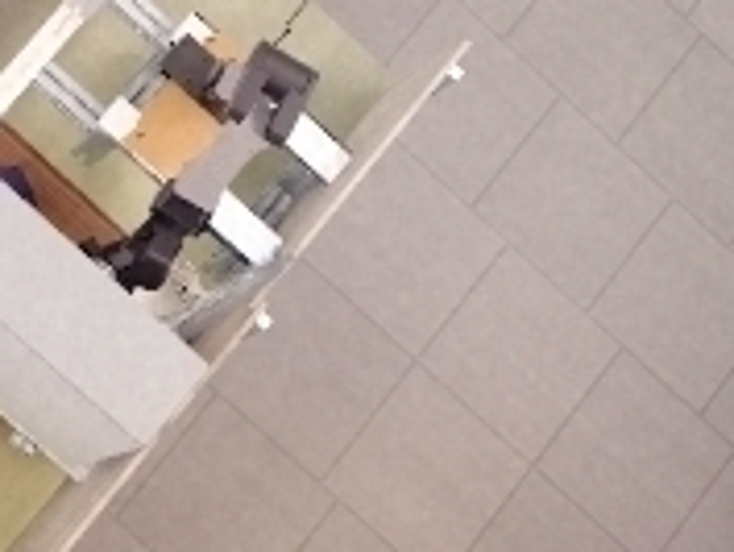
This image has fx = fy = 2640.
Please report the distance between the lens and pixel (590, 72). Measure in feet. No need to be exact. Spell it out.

seventeen feet

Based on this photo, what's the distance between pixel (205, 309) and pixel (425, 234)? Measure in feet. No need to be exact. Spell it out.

five feet

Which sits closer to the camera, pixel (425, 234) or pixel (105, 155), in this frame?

pixel (105, 155)

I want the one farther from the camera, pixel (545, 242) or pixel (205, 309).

pixel (545, 242)

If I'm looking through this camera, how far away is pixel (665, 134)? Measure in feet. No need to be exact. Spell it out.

seventeen feet

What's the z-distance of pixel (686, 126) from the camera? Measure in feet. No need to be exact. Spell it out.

seventeen feet

